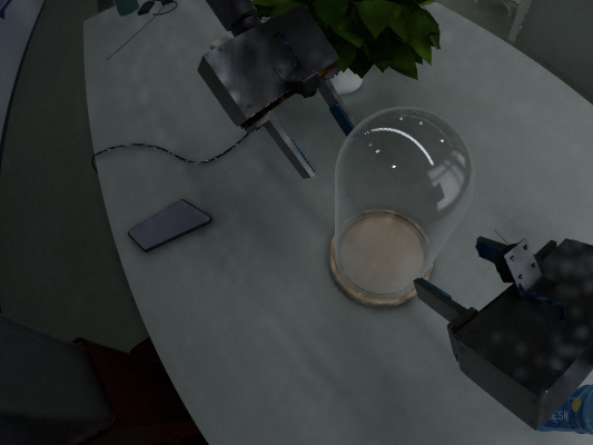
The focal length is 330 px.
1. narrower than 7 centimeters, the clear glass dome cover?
No
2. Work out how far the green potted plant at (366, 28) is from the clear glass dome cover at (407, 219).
33.0 centimeters
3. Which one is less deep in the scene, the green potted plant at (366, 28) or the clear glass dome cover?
The clear glass dome cover
